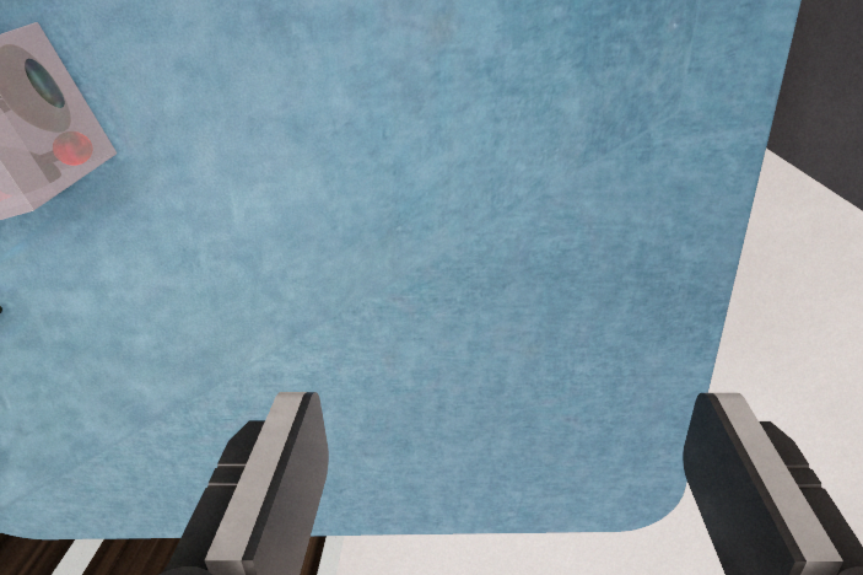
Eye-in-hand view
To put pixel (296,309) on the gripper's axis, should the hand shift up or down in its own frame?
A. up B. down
B
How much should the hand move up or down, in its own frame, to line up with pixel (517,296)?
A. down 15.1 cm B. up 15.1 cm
A
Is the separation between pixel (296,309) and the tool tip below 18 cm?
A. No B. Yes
A
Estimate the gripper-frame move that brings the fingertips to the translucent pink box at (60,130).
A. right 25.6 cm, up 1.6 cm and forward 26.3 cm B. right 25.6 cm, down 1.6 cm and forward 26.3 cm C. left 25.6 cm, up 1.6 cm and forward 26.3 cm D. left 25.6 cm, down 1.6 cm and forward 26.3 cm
D
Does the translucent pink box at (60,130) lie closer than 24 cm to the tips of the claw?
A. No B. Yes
A
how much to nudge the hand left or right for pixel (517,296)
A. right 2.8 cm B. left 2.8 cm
A
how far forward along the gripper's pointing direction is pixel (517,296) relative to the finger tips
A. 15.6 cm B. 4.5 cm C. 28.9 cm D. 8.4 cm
C
